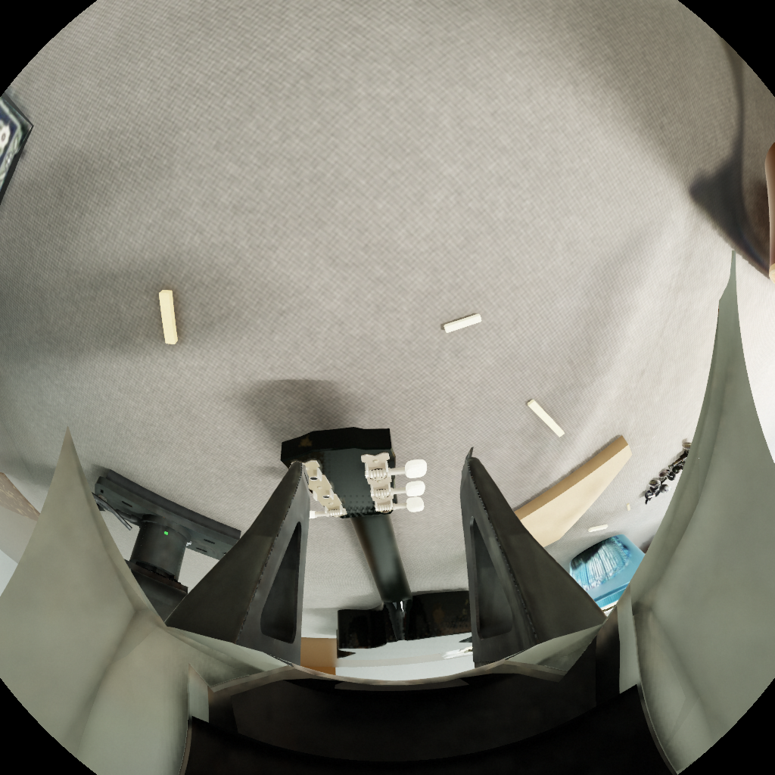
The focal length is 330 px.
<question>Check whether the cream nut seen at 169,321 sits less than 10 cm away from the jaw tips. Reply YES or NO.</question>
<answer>NO</answer>
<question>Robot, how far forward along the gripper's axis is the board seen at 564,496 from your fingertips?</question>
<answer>about 10.0 cm</answer>
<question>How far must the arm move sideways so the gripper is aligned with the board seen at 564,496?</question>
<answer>21.1 cm right</answer>
